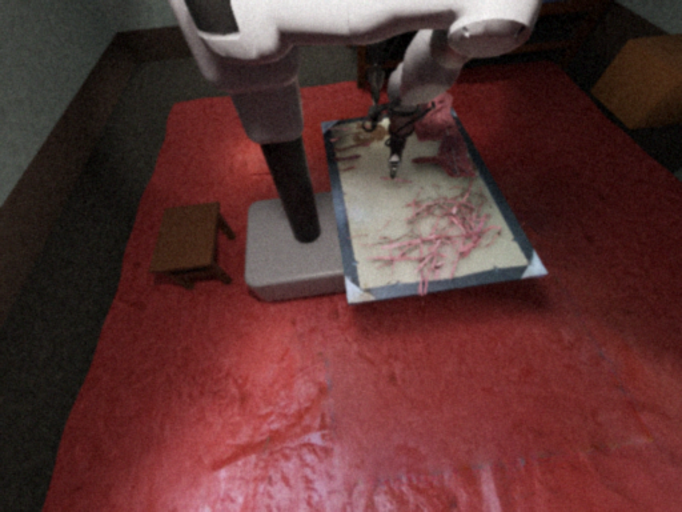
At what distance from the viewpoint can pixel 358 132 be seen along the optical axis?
1135 mm

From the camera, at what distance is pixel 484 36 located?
282 mm

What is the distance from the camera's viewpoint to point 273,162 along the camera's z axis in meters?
0.780

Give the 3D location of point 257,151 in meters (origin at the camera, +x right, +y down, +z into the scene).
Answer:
(-0.602, -0.756, 1.878)

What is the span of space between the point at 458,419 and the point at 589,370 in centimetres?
62.7

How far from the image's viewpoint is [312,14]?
31.2cm

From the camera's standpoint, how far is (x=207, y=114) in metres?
2.135

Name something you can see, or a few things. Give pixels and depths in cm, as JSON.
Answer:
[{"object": "pink woven panel", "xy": [444, 151], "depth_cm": 101.8}, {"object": "low stool", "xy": [169, 258], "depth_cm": 116.0}]

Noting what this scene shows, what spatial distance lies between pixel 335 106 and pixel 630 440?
2.532 meters

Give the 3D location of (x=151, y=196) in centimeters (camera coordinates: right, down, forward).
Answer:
(-124.6, -38.9, 170.4)

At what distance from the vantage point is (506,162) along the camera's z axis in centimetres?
175.5

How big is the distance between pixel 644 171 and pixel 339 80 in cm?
231.6

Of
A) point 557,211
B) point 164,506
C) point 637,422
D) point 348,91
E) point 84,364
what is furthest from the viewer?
point 348,91

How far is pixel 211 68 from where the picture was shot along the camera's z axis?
0.481 m

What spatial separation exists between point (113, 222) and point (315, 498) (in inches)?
72.56

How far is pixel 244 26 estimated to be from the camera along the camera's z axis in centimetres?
33.4

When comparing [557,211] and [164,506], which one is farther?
[557,211]
